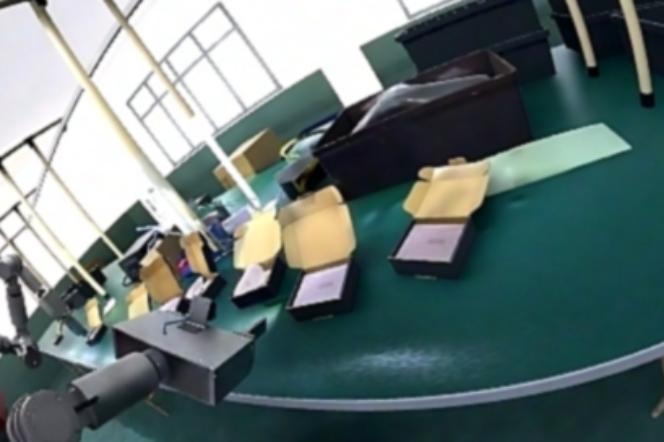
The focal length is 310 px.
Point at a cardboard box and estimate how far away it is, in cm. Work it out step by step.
Position in the image: (195, 249)
Opposite edges: (190, 232), (217, 296)
Apparent span = √((217 - 190)² + (296 - 232)²) = 69 px
Physical span ≈ 17.7 cm
Distance = focal length · physical span / apparent span = 310 · 17.7 / 69 = 79.5 cm
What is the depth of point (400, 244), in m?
0.455
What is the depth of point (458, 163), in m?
0.484
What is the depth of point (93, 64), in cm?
118.5
